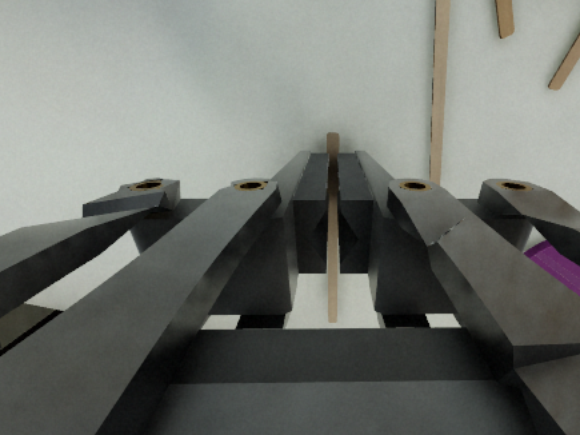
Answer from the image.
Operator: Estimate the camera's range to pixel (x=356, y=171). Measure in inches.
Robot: 3 inches
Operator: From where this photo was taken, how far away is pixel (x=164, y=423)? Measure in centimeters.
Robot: 2 centimeters
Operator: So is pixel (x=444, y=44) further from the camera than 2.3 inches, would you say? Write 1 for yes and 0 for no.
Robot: 1
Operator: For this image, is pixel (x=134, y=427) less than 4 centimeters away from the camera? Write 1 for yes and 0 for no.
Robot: 1
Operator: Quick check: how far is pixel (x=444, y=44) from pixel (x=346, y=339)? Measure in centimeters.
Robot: 12 centimeters
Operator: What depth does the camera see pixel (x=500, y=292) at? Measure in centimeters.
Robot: 2 centimeters
